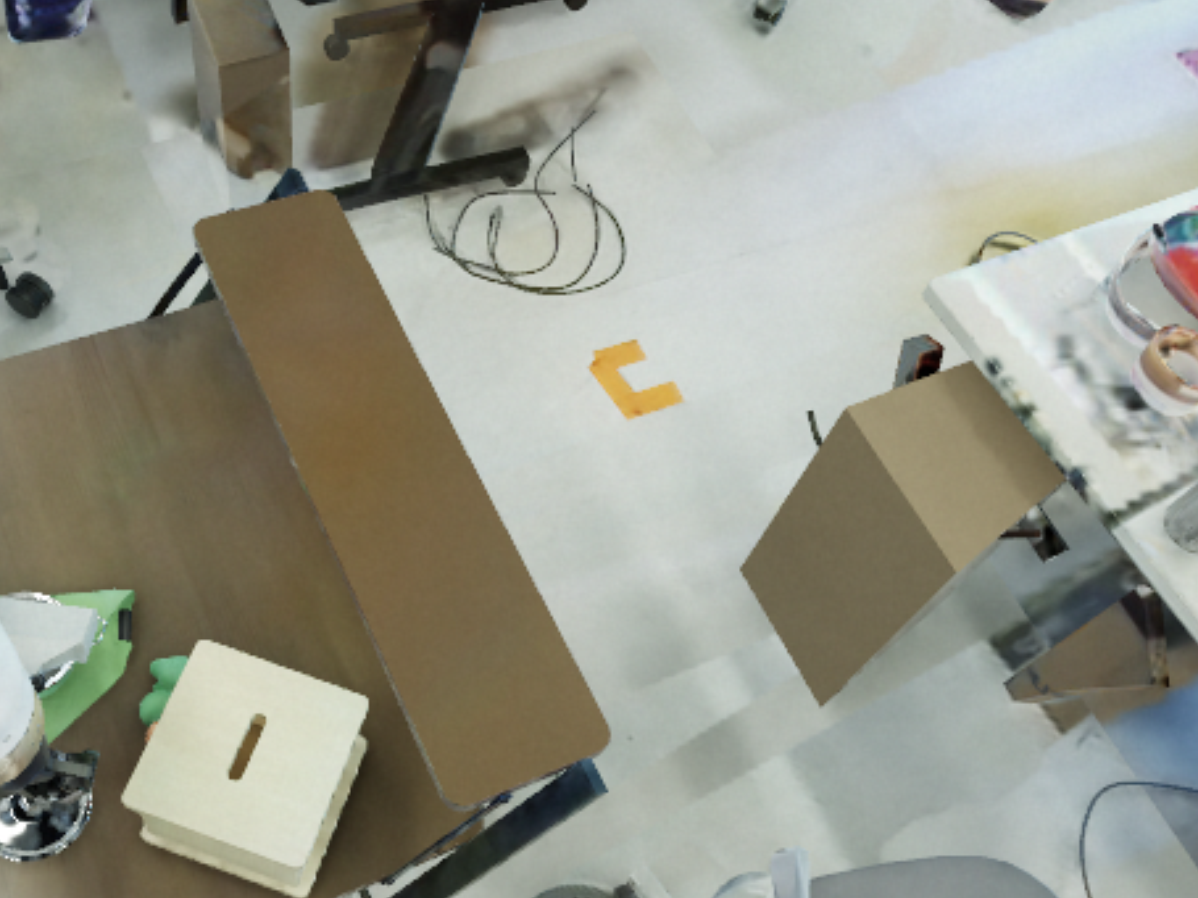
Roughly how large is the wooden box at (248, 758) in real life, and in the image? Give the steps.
Real size ~ 18.3 cm
Edge pixels: (209, 866), (283, 666)
Apparent size = sqrt((283 - 209)**2 + (866 - 666)**2) = 213 px
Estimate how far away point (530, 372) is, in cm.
217.5
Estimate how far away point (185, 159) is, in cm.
233.9
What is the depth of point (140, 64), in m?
2.445
